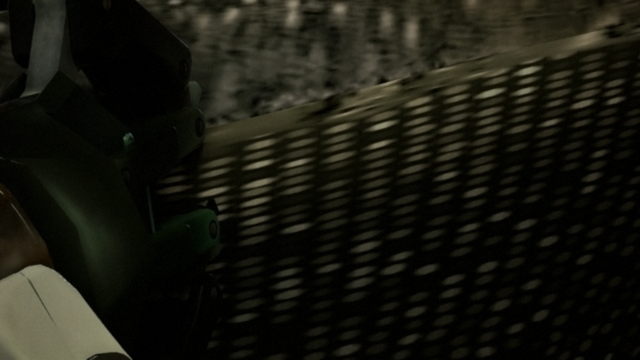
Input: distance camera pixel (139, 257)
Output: In this image, the depth of pixel (139, 257) is roughly 510 mm.
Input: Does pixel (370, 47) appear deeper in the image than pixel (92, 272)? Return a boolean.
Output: True
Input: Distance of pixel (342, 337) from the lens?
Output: Relative to the camera, pixel (342, 337) sits at a depth of 671 mm.
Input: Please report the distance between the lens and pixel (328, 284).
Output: Relative to the camera, pixel (328, 284) sits at a depth of 650 mm.
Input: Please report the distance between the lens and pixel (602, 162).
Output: By my estimate, pixel (602, 162) is 651 mm from the camera.
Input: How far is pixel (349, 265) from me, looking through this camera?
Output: Along the camera's viewing axis, pixel (349, 265) is 647 mm out.
